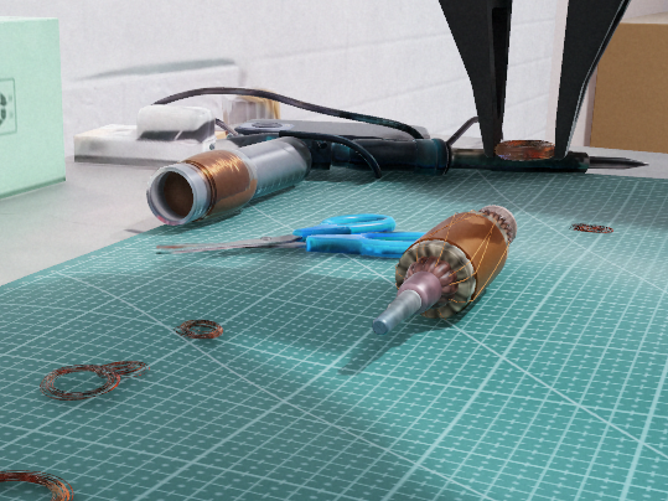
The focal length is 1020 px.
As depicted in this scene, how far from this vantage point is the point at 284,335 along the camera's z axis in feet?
1.26

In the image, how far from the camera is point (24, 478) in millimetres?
244

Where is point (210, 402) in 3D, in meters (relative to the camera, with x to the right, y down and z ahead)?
(-0.038, 0.047, 0.314)

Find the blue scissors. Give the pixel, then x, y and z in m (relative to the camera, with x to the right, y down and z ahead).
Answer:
[332, 238], at (-0.001, -0.006, 0.491)

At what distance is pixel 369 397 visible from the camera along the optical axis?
1.087ft

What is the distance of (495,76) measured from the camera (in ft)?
1.36

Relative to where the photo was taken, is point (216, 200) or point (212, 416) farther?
point (216, 200)

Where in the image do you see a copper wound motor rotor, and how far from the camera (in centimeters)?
(451, 246), 39.6 centimeters

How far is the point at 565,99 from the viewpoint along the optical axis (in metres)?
0.41

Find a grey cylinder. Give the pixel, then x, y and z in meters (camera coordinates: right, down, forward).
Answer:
(242, 180), at (-0.052, -0.039, 0.573)

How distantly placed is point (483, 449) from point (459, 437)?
11mm

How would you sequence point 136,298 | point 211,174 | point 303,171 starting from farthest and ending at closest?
point 303,171 > point 211,174 > point 136,298

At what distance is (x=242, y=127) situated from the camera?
2.768 ft

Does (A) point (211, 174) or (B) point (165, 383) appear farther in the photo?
(A) point (211, 174)

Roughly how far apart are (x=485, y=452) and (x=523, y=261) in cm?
20.4

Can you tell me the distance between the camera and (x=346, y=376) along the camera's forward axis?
1.148 feet

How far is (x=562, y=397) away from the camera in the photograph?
1.096 feet

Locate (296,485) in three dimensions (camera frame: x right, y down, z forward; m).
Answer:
(-0.009, 0.058, 0.254)

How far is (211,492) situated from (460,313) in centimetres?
18.7

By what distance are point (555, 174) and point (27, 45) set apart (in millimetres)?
358
